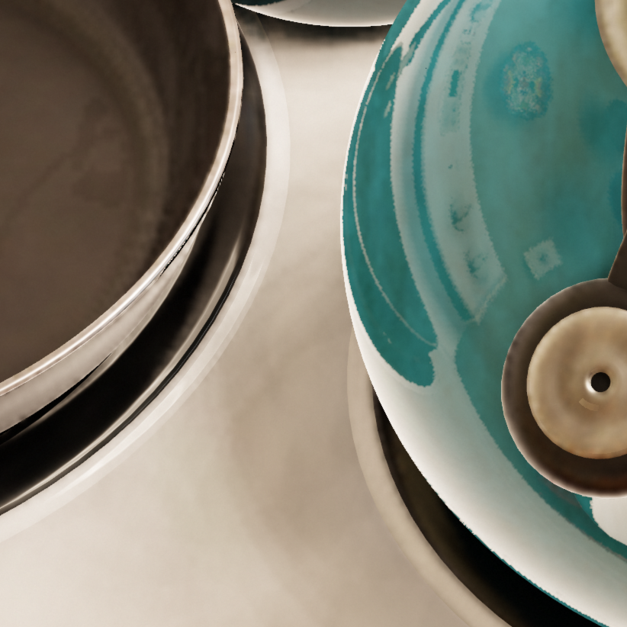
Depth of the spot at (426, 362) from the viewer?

About 70.2 cm

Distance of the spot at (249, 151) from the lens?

About 84.4 cm

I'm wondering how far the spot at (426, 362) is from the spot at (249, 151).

About 15.5 cm

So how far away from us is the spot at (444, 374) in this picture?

About 69.8 cm

